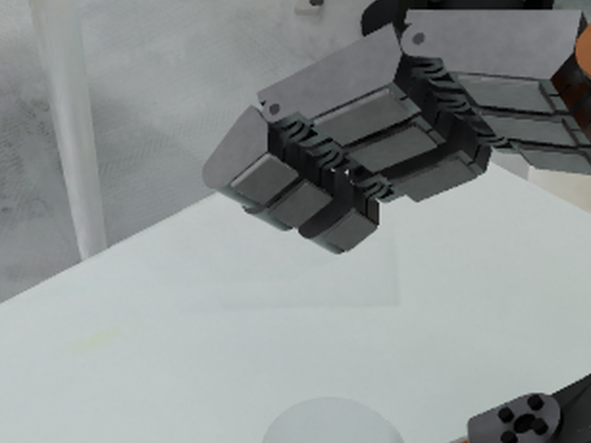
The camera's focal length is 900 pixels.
Camera distance of the surface at (368, 247)? Answer in meters.
Answer:
0.755
how much farther is the surface at (441, 112) compared to the surface at (524, 12)
Answer in meters.
Answer:
0.068
Along the viewing direction, how far away is the surface at (374, 303)? Answer in meters.
Answer:
0.703
From the viewpoint of this shot, is the surface at (524, 101) under 0.2 metres away? (Y/N)
Answer:
N
How far away does the surface at (414, 347) sit from the point where this was shot? Answer in meters.
Answer:
0.668
The surface at (322, 359) is less than 0.3 metres from camera, true? (Y/N)
Answer:
N
